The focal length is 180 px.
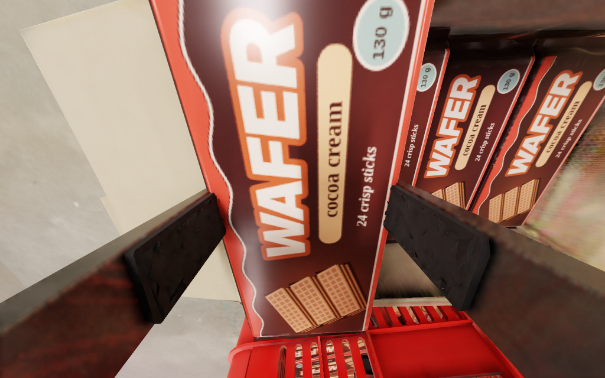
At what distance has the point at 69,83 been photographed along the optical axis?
0.109m

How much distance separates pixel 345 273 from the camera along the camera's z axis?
0.342ft

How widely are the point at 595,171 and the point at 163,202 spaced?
40.4cm

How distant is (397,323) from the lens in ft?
0.620

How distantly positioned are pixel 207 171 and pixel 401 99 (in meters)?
0.078

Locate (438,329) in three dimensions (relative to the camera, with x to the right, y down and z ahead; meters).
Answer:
(0.132, 0.137, 0.180)

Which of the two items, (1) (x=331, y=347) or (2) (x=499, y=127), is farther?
(1) (x=331, y=347)

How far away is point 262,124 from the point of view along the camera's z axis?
0.068 meters

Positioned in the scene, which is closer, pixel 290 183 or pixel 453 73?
pixel 290 183

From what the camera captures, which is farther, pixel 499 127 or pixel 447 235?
pixel 499 127

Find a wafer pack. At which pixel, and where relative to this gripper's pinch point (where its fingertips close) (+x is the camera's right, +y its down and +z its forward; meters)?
[511, 169], offset (0.230, -0.029, 0.110)

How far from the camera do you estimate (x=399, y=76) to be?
62 millimetres

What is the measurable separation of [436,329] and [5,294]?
170.7 cm

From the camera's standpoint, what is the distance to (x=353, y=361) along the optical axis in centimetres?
16.6

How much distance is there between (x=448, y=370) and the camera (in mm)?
153

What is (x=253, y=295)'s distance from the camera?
11.0cm

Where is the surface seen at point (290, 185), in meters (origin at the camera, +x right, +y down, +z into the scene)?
(-0.005, -0.002, 0.079)

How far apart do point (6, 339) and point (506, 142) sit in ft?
0.995
